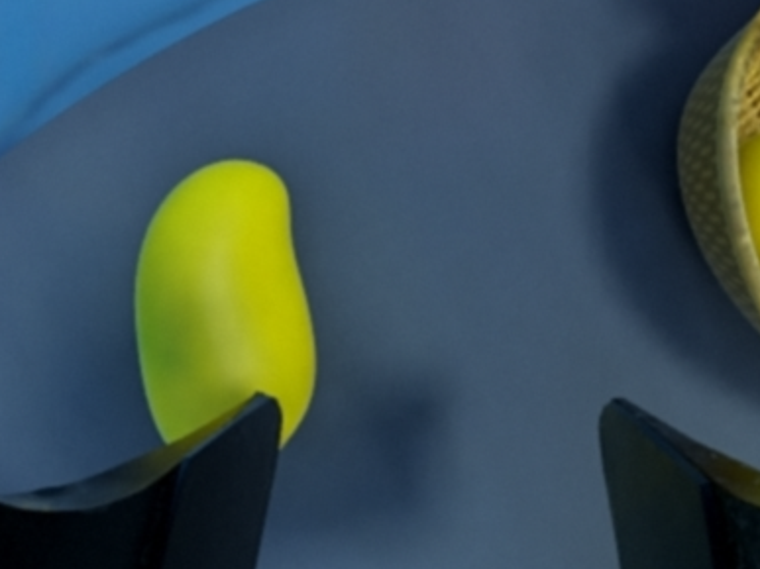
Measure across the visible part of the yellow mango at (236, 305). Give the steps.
True span: about 6.0 cm
Endpoints: (135, 317), (306, 298)
Span in pixels = sqrt((306 - 135)^2 + (317 - 298)^2) = 172 px
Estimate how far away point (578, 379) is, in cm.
24.2
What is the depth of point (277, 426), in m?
0.15
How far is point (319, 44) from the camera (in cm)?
21.2
